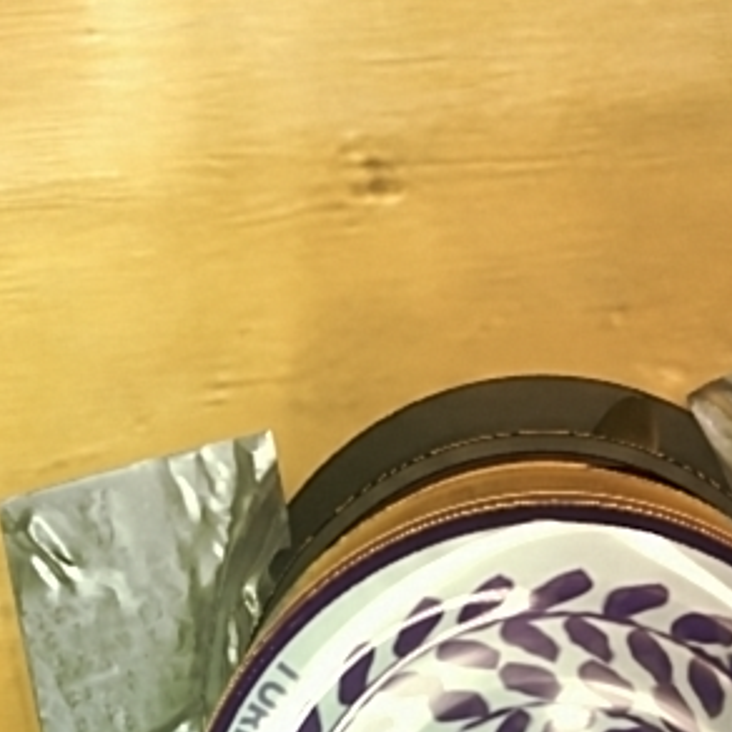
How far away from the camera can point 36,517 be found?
278 millimetres

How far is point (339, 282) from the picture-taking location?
0.276 m

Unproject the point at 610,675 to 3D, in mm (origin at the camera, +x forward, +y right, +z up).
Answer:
(136, 21, -26)

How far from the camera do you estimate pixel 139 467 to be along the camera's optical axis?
27.7 centimetres

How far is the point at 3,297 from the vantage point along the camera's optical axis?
0.281 metres

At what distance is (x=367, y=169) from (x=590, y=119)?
3.9 centimetres

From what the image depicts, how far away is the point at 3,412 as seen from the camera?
11.03 inches

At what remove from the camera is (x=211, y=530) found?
0.275 metres

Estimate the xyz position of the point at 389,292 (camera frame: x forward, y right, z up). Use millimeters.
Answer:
(275, 4, 13)

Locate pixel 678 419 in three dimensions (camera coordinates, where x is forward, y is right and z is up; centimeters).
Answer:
(26.4, 5.2, -0.9)

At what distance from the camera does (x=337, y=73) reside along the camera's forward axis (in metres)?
0.278

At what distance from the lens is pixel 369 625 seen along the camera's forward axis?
0.451ft

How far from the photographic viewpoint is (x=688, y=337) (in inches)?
10.61
